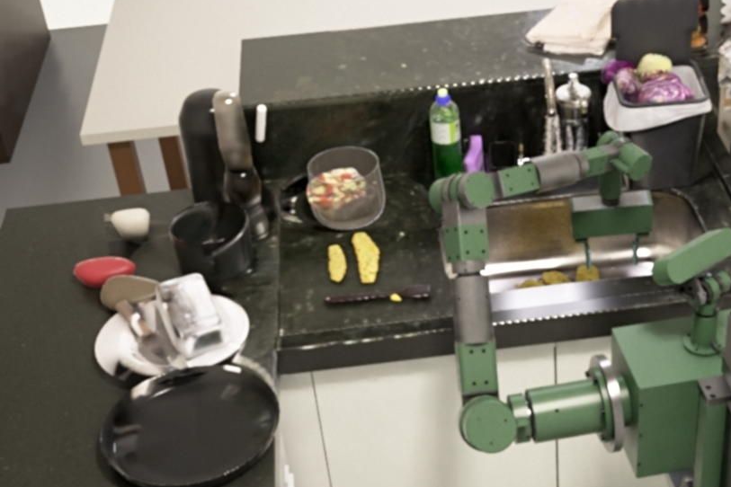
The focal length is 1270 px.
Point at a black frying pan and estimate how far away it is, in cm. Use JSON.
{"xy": [158, 438], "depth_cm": 211.1}
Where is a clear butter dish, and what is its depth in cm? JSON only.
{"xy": [181, 309], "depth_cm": 228.0}
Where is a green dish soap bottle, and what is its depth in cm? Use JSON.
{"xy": [442, 154], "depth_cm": 264.6}
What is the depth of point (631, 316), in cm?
233.4
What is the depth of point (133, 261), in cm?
254.1
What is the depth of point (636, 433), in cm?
208.9
